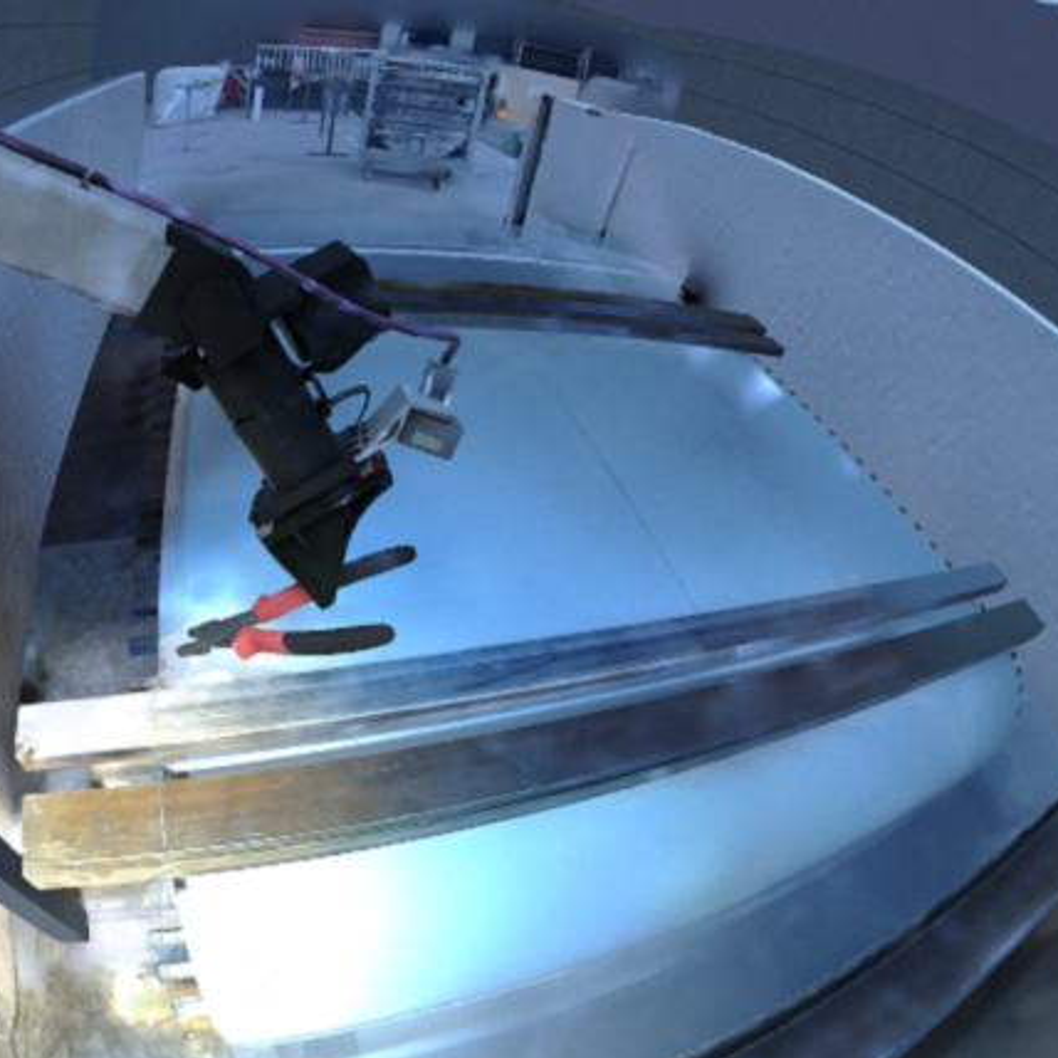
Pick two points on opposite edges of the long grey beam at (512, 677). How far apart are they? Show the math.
Actual size ≈ 6.2 cm
Opposite edges: (507, 643), (516, 704)
Apparent size = sqrt((516 - 507)^2 + (704 - 643)^2) = 62 px
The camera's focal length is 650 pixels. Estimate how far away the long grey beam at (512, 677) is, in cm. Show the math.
Distance from the camera = focal length * actual size / apparent size = 650 * 6.2 / 62 = 65.0 cm
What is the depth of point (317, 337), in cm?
37.7
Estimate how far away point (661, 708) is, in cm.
62.2
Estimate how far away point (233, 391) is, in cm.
37.1
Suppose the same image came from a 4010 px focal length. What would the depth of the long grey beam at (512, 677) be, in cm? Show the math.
Distance from the camera = focal length * actual size / apparent size = 4010 * 6.2 / 62 = 401.0 cm
